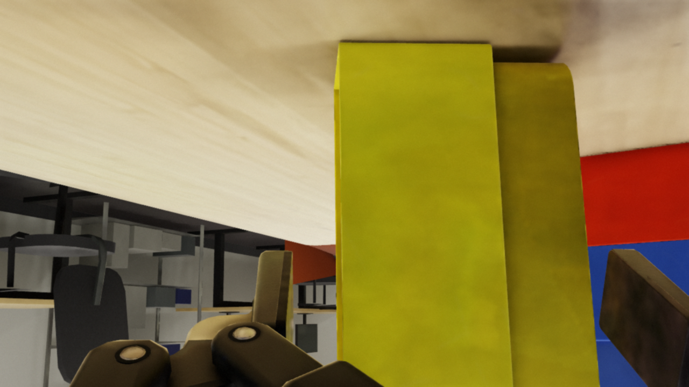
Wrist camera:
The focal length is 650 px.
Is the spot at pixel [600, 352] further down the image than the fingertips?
Yes
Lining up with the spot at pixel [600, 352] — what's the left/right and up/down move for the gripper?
Right by 3.1 inches, down by 2.6 inches
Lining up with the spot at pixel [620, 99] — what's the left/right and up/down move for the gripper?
Right by 2.4 inches, up by 1.5 inches
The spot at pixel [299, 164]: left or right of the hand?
Left
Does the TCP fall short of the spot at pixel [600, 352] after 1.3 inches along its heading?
Yes
